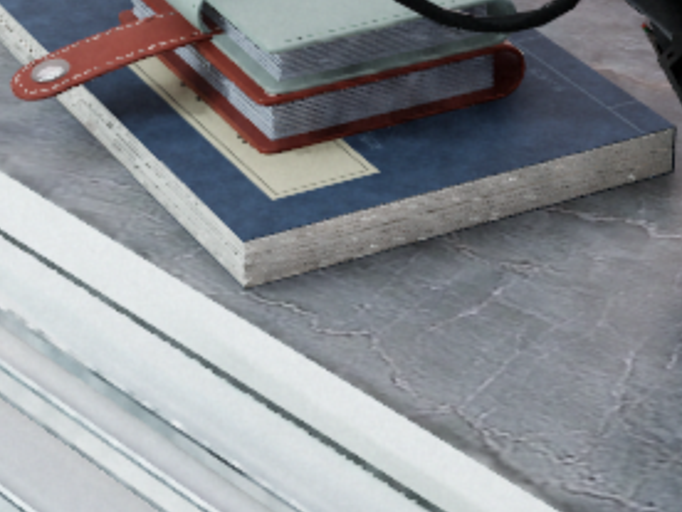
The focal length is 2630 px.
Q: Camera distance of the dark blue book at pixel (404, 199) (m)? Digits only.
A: 0.667
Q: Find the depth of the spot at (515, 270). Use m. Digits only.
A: 0.662
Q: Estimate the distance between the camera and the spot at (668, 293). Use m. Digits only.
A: 0.651
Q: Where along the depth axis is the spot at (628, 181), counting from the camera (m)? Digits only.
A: 0.700
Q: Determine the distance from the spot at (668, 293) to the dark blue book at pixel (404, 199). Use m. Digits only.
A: 0.071
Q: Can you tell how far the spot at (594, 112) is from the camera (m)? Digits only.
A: 0.707
